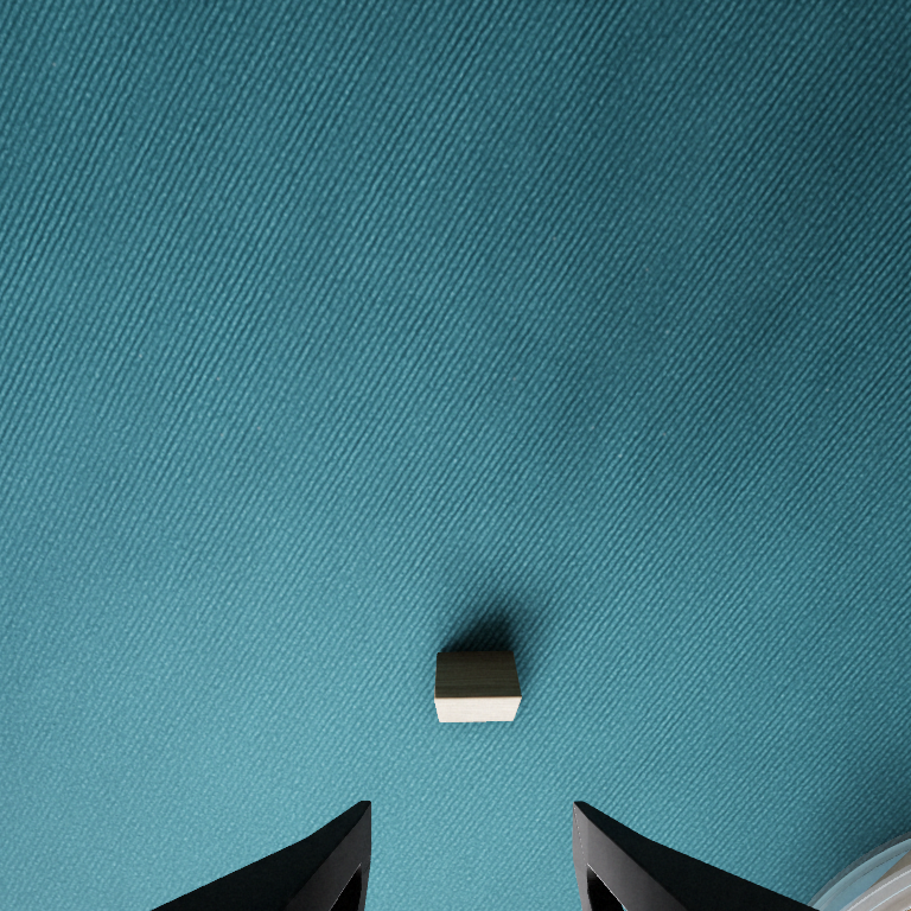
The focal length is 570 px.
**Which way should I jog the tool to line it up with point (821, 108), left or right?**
Right, I think.

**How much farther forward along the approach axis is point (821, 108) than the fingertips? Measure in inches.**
It's 1.3 in.

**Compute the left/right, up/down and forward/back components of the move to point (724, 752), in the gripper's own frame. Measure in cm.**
Move 9.6 cm right, 2.1 cm down and 7.3 cm forward.

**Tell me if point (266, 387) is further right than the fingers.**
No

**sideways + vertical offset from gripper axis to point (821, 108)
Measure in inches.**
Aligning the claw with point (821, 108) in the gripper's own frame takes 4.2 in right and 7.7 in up.

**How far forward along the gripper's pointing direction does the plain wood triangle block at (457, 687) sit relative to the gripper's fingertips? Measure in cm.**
I'd say 4.4 cm.

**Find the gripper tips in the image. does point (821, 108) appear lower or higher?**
Point (821, 108) is higher in the image.

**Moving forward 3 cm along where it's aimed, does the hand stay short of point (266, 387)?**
Yes

